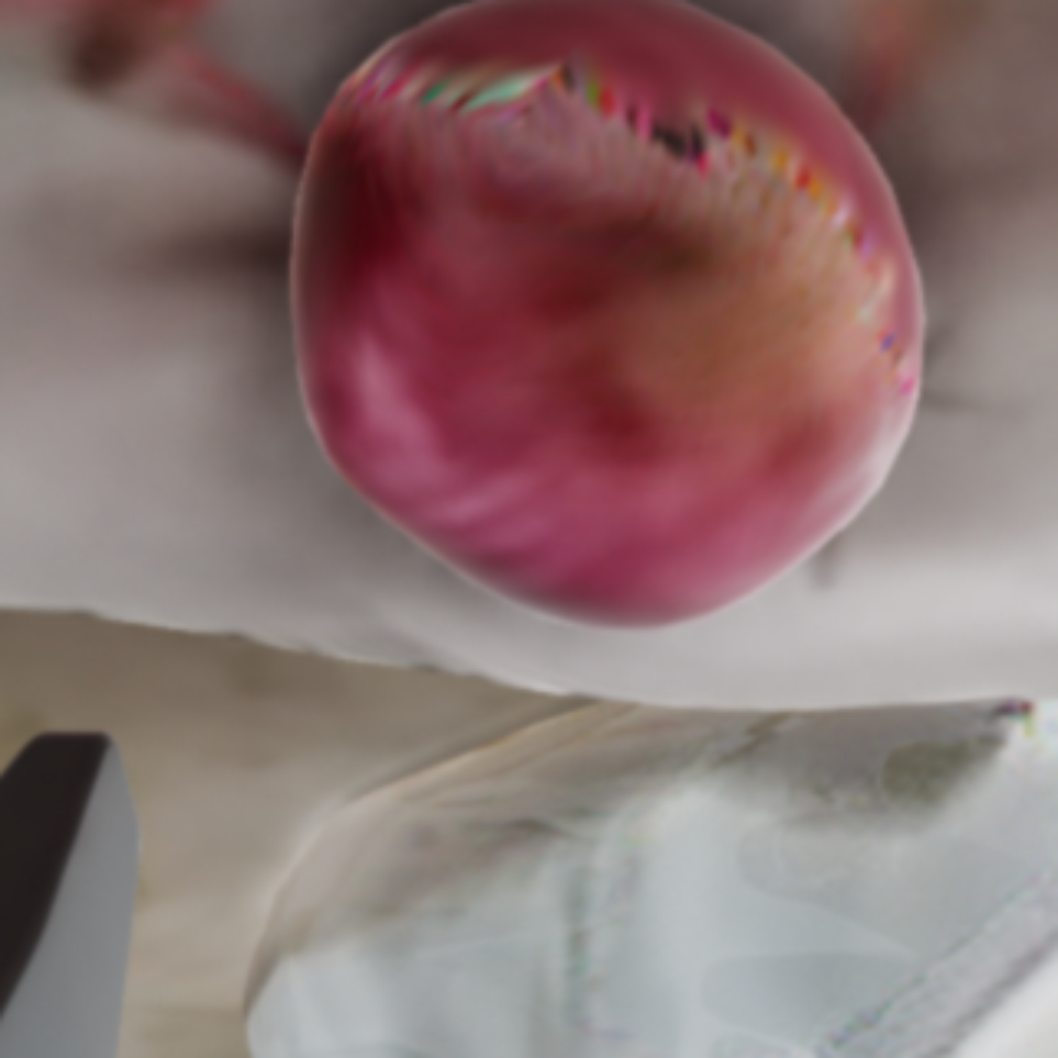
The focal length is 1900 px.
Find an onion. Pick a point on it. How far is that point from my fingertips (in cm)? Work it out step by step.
Where the fingertips would meet: at (634, 788), depth ≈ 10.5 cm
Onion: at (670, 238), depth ≈ 11.5 cm
Ahead = object depth − fingertip depth = 11.5 − 10.5 = 1.0 cm
Right of the fingertips ≈ 0.2 cm
Down from the fingertips ≈ -3.1 cm
Straight-line distance = √(ahead² + right² + down²) = √(1.0² + 0.2² + (-3.1)²) = 3.3 cm
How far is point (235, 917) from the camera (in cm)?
26.7
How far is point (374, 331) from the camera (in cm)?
11.5
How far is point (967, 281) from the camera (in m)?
0.145
